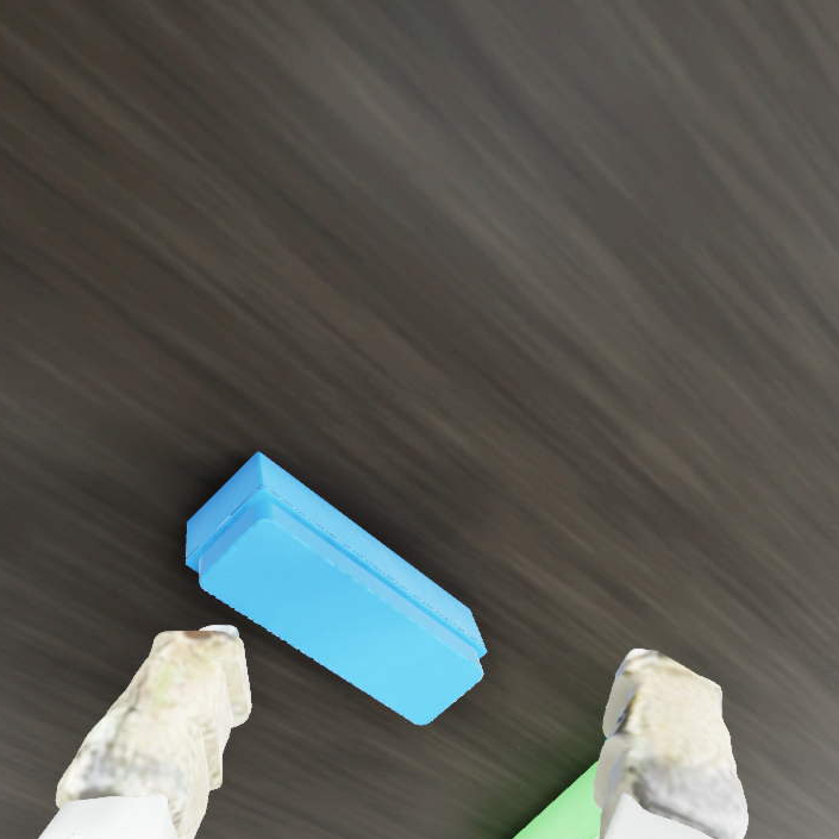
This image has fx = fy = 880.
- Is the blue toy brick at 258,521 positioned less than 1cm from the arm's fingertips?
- No.
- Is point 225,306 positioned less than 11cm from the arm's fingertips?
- Yes.
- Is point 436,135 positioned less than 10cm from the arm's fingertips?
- Yes.
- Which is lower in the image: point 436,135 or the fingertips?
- The fingertips.
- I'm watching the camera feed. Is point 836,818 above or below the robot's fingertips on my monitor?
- Below.
